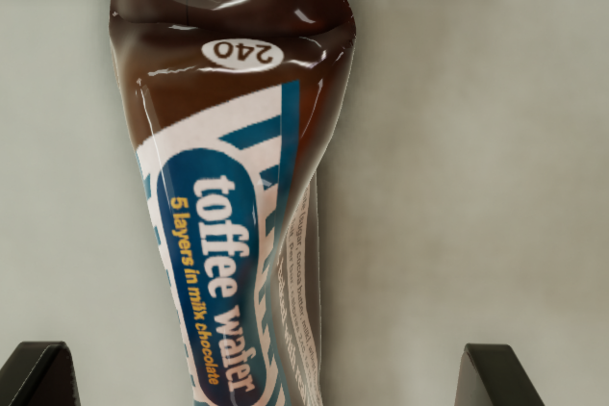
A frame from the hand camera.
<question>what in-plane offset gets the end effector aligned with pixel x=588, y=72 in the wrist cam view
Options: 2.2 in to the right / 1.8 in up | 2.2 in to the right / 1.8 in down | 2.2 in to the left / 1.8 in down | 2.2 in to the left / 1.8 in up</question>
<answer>2.2 in to the right / 1.8 in up</answer>
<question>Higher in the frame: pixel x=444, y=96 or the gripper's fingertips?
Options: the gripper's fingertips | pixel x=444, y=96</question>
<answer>pixel x=444, y=96</answer>
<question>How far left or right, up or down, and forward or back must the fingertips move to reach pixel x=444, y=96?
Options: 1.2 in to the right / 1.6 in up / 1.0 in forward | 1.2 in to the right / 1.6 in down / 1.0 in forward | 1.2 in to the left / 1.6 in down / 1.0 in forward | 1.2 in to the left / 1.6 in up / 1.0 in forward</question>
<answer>1.2 in to the right / 1.6 in up / 1.0 in forward</answer>
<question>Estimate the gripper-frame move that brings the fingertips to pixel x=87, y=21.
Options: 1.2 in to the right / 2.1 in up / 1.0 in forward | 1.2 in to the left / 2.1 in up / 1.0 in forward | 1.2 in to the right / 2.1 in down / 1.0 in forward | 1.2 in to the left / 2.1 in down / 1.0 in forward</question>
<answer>1.2 in to the left / 2.1 in up / 1.0 in forward</answer>
